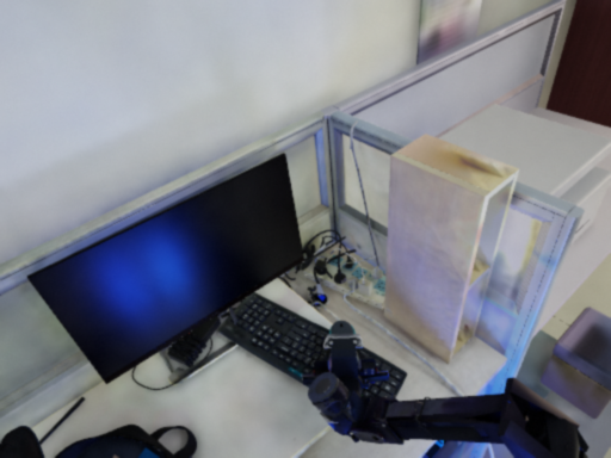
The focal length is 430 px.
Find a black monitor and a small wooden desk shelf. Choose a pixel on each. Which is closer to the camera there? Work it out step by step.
Black monitor: pixel (127, 286), depth ≈ 85.9 cm
Small wooden desk shelf: pixel (454, 191), depth ≈ 76.5 cm
Compare the depths: 76.5 < 85.9
Closer to the camera: small wooden desk shelf
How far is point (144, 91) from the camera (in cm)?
84.7
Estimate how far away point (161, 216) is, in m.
0.838
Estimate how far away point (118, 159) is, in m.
0.875
